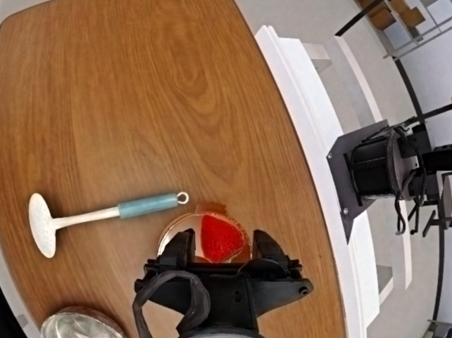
Prompt: How far left or right should I steer the arm to line up with pixel (100, 195)? Use cm. Tell me briefly.
Response: Maybe 11.8 cm left.

Prompt: Fingertips: closer than 16 cm to pixel (365, 161)?
Response: No

Prompt: Is pixel (103, 204) inside 5 cm of the manipulator's finger tips?
Response: No

Prompt: by how far is pixel (100, 195) above or below the gripper axis in the wrist cam image
Use cm. Tell me briefly.
Response: Nudge it 3.2 cm up.

Prompt: would 3 cm of forward travel leave the gripper short of pixel (100, 195)
Response: No

